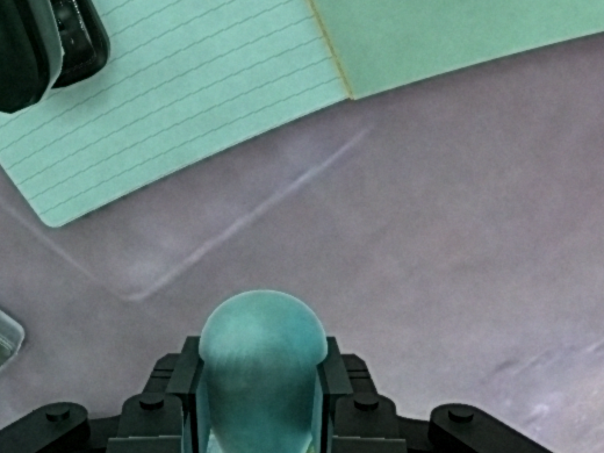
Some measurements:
**Which lies at the greater depth: point (x=24, y=433) or the turquoise toy hammer near (x=250, y=339)?**
turquoise toy hammer near (x=250, y=339)

**What's the camera's distance to point (x=381, y=43) in m?**
0.192

**Which lies at the greater depth: point (x=525, y=12) or point (x=237, y=393)?**
point (x=525, y=12)

**Looking at this photo, what's the depth of point (x=27, y=141) in m?**
0.207

